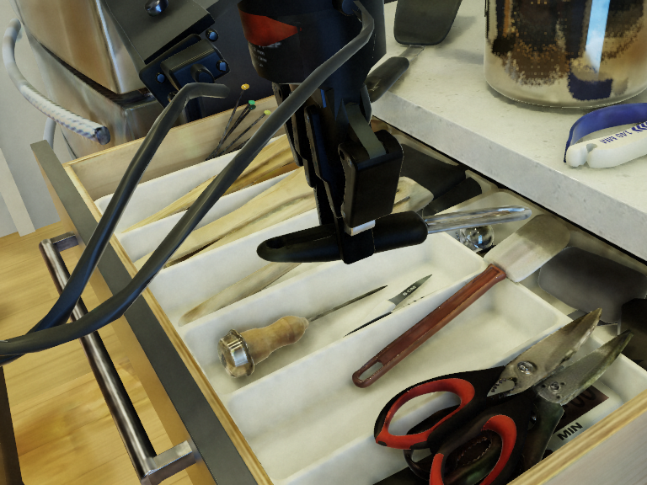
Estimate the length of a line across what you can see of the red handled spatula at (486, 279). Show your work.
Physical size ~ 23.8 cm
Endpoints: (352, 381), (561, 223)
Apparent size = sqrt((561 - 352)**2 + (381 - 223)**2) = 262 px
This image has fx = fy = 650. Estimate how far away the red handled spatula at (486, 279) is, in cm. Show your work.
Depth = focal length * physical size / apparent size = 650 * 23.8 / 262 = 59.0 cm
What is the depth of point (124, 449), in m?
1.468
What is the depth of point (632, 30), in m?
0.540
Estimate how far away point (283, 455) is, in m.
0.503
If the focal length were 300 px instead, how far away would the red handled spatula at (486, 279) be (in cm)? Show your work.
Depth = focal length * physical size / apparent size = 300 * 23.8 / 262 = 27.3 cm
